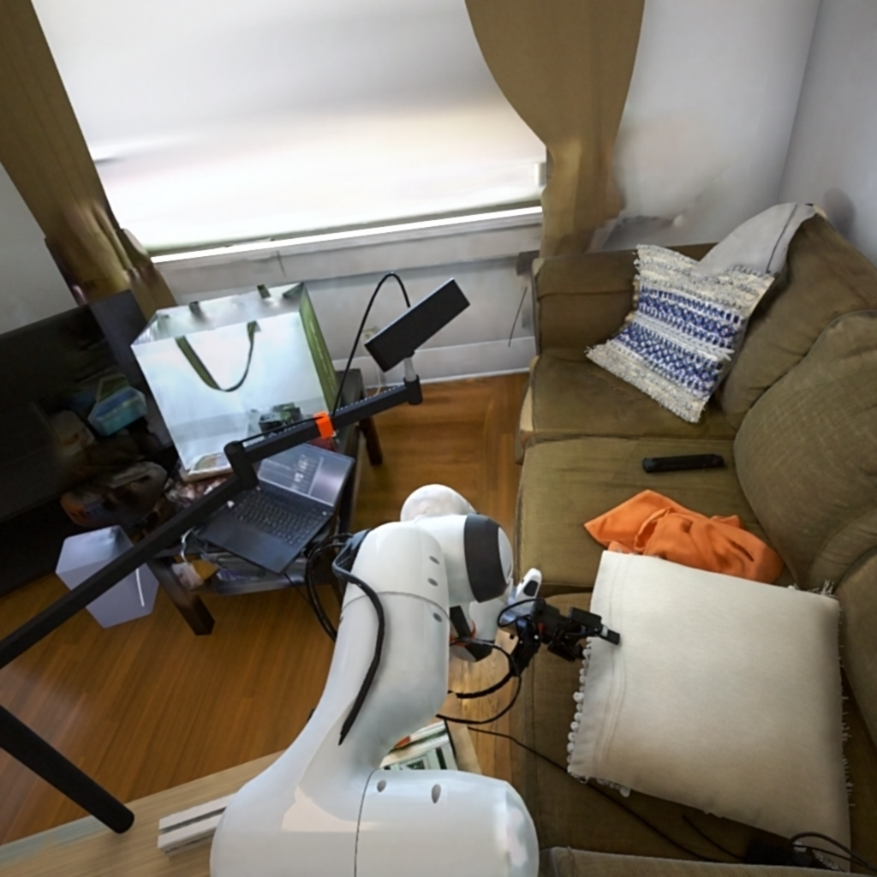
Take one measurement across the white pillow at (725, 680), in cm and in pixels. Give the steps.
True size: about 42.2 cm
Edge pixels: (705, 813), (742, 579)
Size in pixels = sqrt((742 - 705)^2 + (813 - 579)^2) = 237 px
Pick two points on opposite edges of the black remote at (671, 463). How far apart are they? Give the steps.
True size: about 21.2 cm
Edge pixels: (642, 466), (723, 459)
Size in pixels = sqrt((723 - 642)^2 + (466 - 459)^2) = 81 px
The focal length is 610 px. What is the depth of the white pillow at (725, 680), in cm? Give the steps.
Depth = focal length * true size / size in pixels = 610 * 42.2 / 237 = 108.6 cm
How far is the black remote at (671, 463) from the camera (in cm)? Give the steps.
Depth = focal length * true size / size in pixels = 610 * 21.2 / 81 = 159.7 cm
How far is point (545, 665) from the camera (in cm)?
126.1
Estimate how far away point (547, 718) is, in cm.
117.4
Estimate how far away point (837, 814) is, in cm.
95.4
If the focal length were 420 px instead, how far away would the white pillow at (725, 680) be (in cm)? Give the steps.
Depth = focal length * true size / size in pixels = 420 * 42.2 / 237 = 74.8 cm
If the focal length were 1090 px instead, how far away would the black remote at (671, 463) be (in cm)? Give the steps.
Depth = focal length * true size / size in pixels = 1090 * 21.2 / 81 = 285.3 cm
